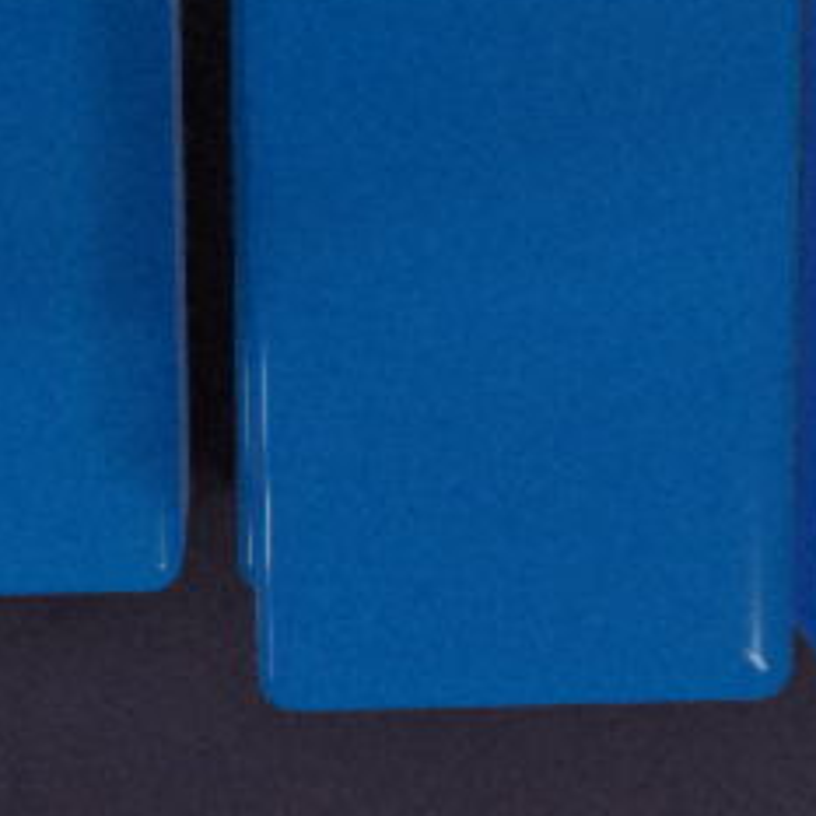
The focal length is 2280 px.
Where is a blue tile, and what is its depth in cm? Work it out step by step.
Position in the image: (439, 124)
Edge pixels: (252, 329), (798, 321)
Size in the image = sqrt((798 - 252)**2 + (329 - 321)**2) = 546 px
Real size ~ 3.6 cm
Distance = focal length * real size / size in the image = 2280 * 3.6 / 546 = 15.0 cm
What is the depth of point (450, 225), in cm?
14.9
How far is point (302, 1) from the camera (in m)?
0.147
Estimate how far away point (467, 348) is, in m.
0.150
